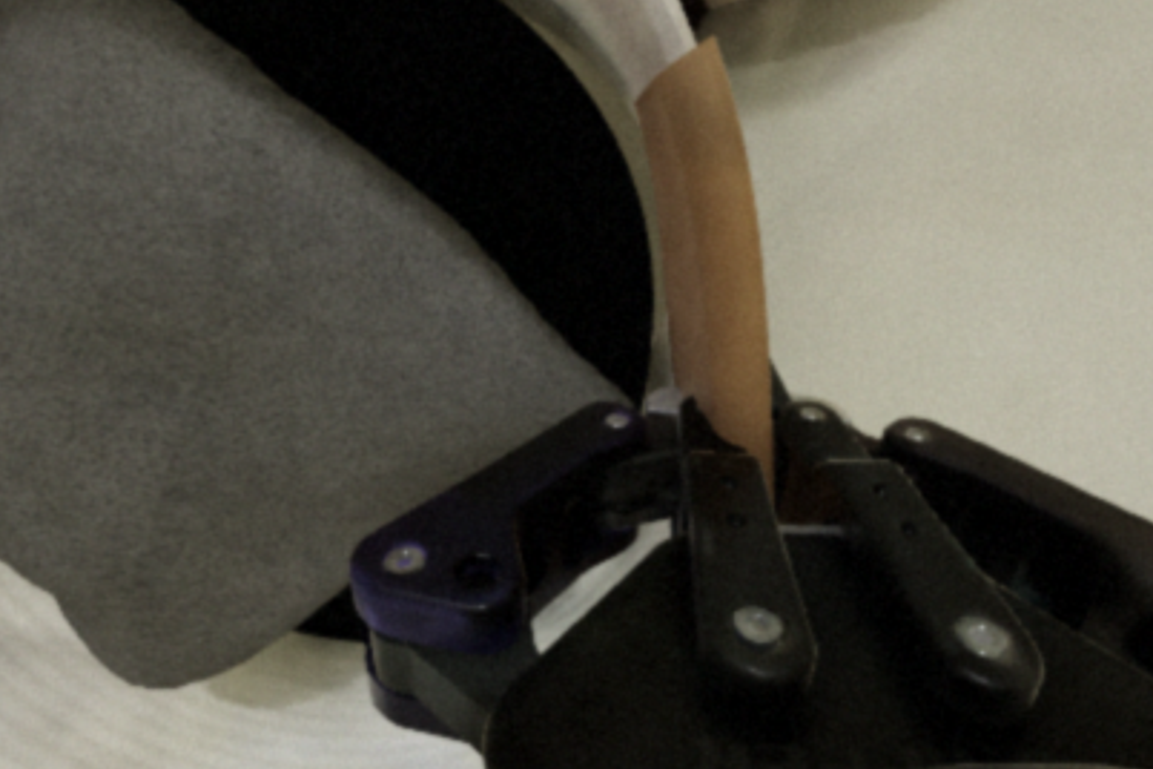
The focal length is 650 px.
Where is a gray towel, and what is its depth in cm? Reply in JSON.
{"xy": [98, 219], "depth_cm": 18.3}
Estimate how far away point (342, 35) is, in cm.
26.8
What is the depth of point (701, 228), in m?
0.106
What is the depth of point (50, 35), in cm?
17.8
